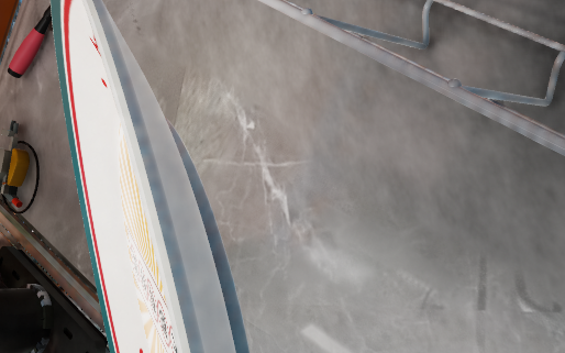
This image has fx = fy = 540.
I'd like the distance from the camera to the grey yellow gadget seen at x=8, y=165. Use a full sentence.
The scene depth at the grey yellow gadget seen at x=8, y=165 is 59.6 centimeters.
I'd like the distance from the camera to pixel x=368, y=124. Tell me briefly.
The scene depth at pixel x=368, y=124 is 36.0 centimeters.
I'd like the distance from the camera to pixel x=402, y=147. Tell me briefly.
The scene depth at pixel x=402, y=147 is 34.3 centimeters.
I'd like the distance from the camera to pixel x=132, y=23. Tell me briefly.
The scene depth at pixel x=132, y=23 is 52.7 centimeters.
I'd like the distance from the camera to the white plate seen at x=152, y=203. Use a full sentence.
The scene depth at the white plate seen at x=152, y=203 is 6.5 centimeters.
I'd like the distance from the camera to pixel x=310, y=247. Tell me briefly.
The scene depth at pixel x=310, y=247 is 37.3 centimeters.
